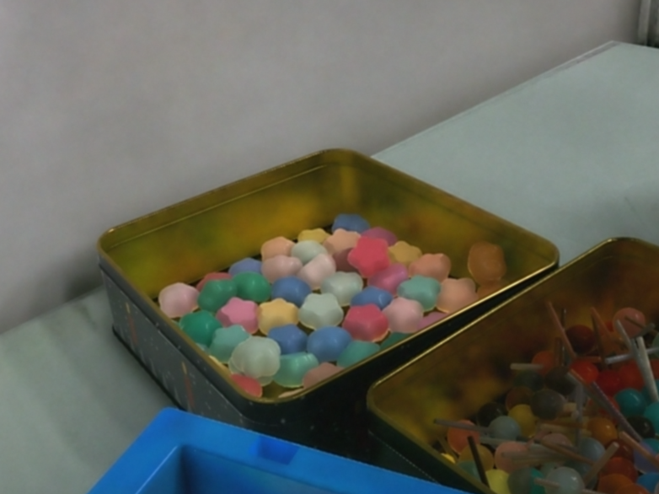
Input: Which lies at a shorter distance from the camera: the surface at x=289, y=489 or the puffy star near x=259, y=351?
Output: the surface at x=289, y=489
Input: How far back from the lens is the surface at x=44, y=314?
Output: It's roughly 47.6 cm from the lens.
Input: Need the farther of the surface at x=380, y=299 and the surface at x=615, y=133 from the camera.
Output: The surface at x=615, y=133, by depth.
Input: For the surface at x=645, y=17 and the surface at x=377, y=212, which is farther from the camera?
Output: That's the surface at x=645, y=17.
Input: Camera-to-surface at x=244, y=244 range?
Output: Approximately 50.1 cm.
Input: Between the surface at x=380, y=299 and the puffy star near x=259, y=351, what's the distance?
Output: Best guess: 8.1 cm.
